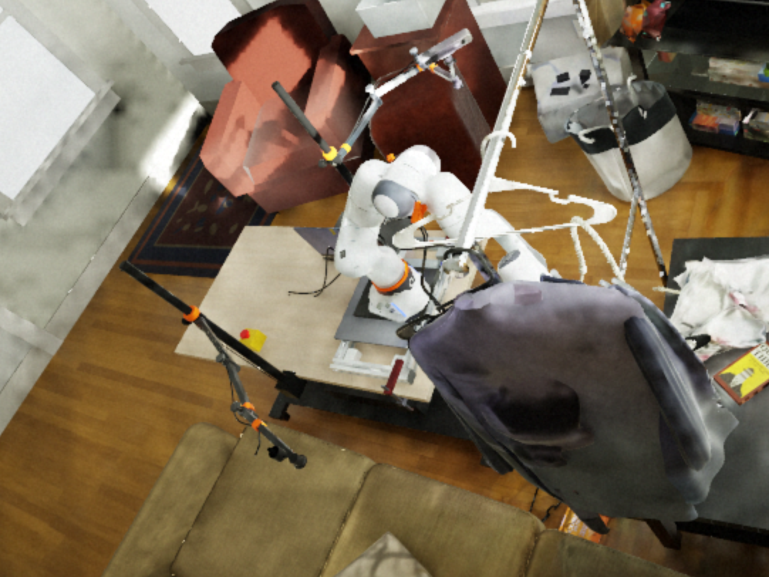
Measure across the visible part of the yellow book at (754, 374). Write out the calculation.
Actual size ≈ 11.0 cm
Edge pixels: (741, 355), (764, 387)
Size in pixels = √((764 - 741)² + (387 - 355)²) = 39 px
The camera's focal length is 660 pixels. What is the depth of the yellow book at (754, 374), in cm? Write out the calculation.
Depth = focal length × actual size / size in pixels = 660 × 11.0 / 39 = 186.2 cm
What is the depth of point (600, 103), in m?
2.828
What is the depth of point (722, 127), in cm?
285.6
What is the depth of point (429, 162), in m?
1.630
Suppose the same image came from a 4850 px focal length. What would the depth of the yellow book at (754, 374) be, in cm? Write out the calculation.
Depth = focal length × actual size / size in pixels = 4850 × 11.0 / 39 = 1367.9 cm
